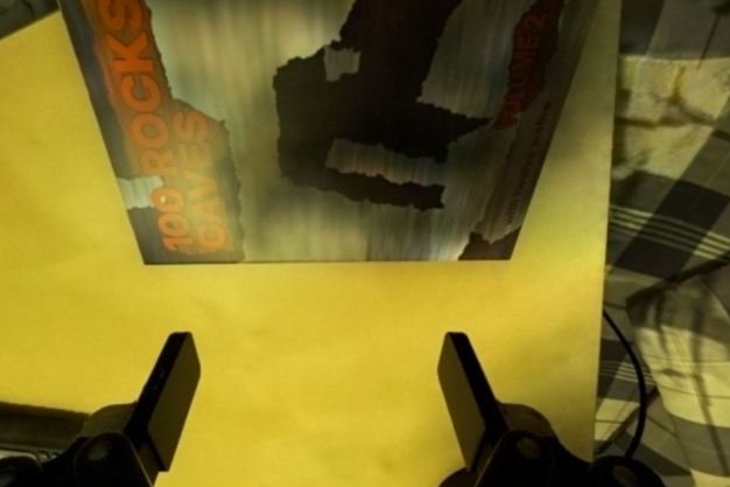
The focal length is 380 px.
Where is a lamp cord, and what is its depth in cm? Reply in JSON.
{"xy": [638, 430], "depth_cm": 29.8}
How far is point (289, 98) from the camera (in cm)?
13.5
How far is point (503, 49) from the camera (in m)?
0.125
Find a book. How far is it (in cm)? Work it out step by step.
Position in the image: (343, 169)
Edges: (98, 125), (562, 110)
Size in pixels = sqrt((562 - 98)^2 + (125 - 110)^2) = 464 px
Actual size ≈ 16.9 cm
Depth = focal length * actual size / size in pixels = 380 * 16.9 / 464 = 13.8 cm
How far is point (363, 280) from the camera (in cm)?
21.4
